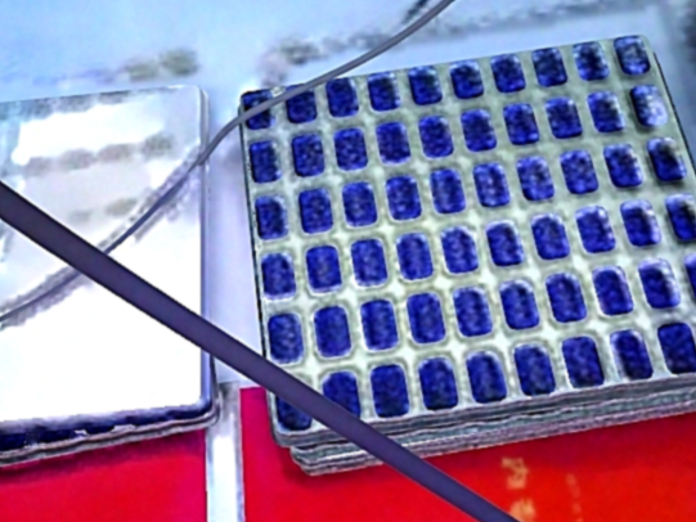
How far does the camera sit from the flat tray located at x=30, y=445?
A. 32.5 cm B. 69.4 cm
B
So how far away from us is the grid tray located at x=479, y=235 in this picture?
A. 139.7 cm B. 35.2 cm C. 70.2 cm D. 278.3 cm
C
Give me the direct distance from pixel x=448, y=121 to the grid trays located at x=589, y=410.
A. 11.6 cm B. 20.2 cm
B
